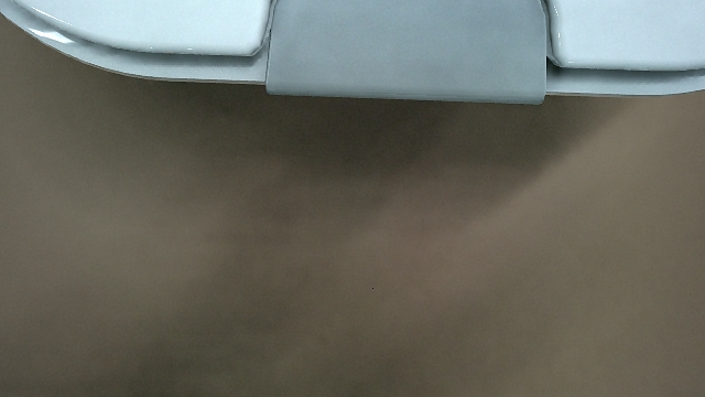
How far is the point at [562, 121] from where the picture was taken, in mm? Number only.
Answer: 318
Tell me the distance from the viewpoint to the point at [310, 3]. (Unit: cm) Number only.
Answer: 15.2
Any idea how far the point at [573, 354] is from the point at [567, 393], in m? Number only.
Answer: 0.023
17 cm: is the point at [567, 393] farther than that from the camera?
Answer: yes
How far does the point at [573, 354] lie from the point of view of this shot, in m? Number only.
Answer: 0.352
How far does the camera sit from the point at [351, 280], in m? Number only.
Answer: 0.342
